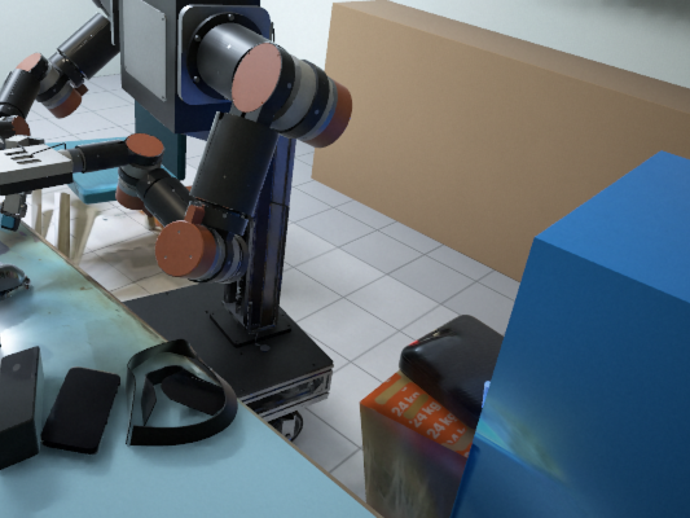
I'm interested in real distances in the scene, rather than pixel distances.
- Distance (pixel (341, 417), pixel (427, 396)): 594 mm
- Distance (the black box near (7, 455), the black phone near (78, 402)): 116 mm
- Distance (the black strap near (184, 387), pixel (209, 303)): 1094 mm
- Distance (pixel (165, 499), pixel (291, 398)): 1067 mm
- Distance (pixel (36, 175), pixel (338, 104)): 493 mm
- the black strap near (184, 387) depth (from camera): 992 mm
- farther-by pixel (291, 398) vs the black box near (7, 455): 1061 mm
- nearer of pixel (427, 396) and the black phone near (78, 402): the black phone near (78, 402)
